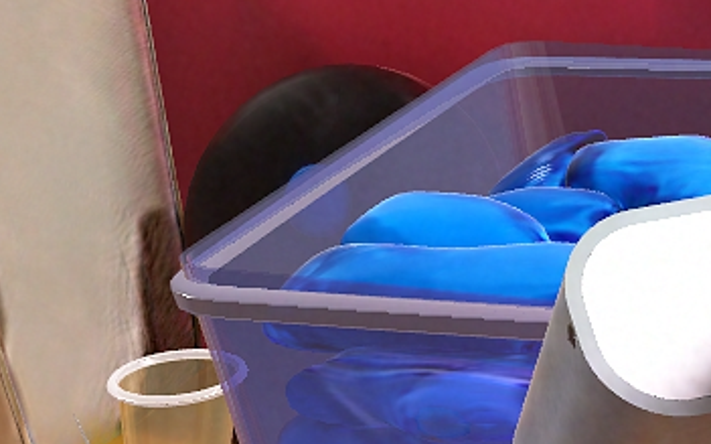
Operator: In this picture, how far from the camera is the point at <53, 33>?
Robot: 117.3 centimeters.
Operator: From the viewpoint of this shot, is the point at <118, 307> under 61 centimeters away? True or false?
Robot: False.
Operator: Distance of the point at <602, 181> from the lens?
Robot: 106.5 centimeters.
